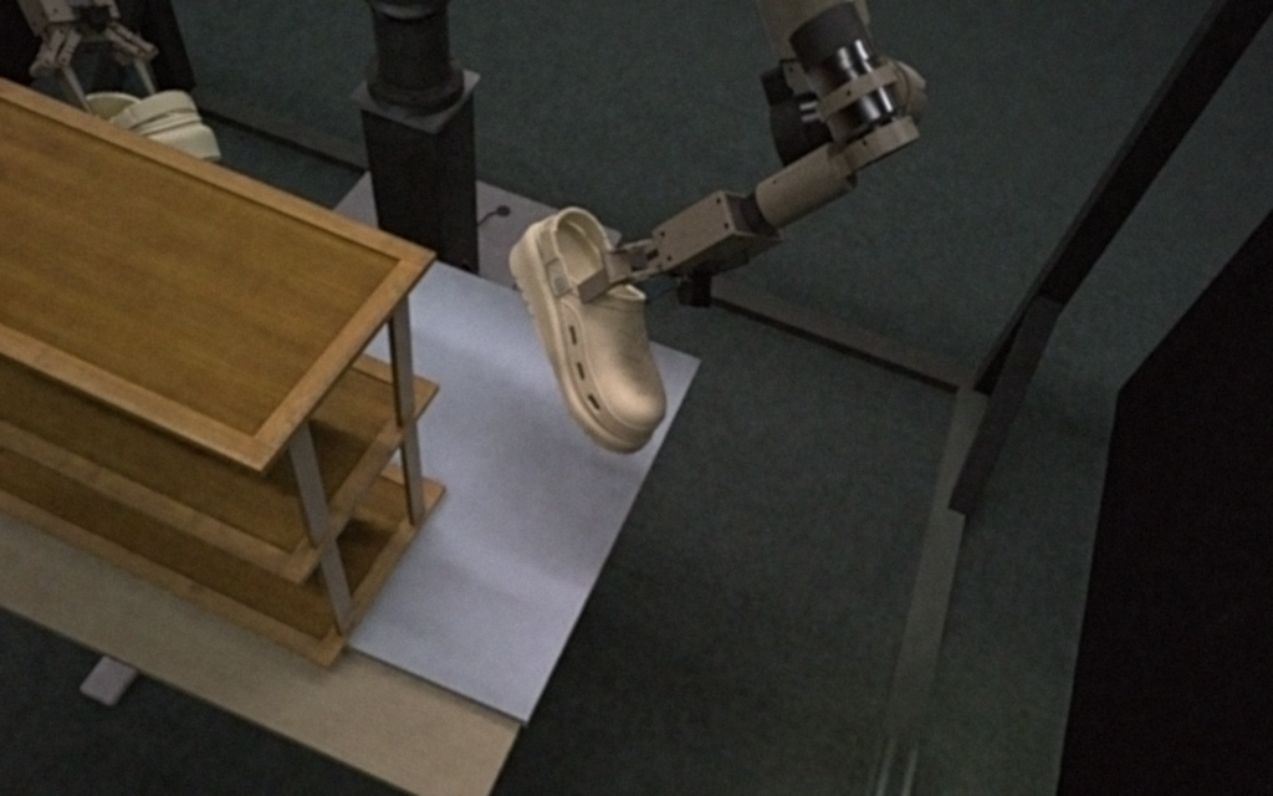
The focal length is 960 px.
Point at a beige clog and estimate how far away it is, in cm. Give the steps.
Location: (613, 394)
Opposite edges: (551, 216), (643, 447)
Size in the image = √((643 - 551)² + (447 - 216)²) = 249 px
Physical size ≈ 24.6 cm
Depth = focal length · physical size / size in the image = 960 · 24.6 / 249 = 94.8 cm
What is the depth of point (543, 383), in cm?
117.3
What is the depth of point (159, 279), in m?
0.729
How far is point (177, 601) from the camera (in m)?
0.985
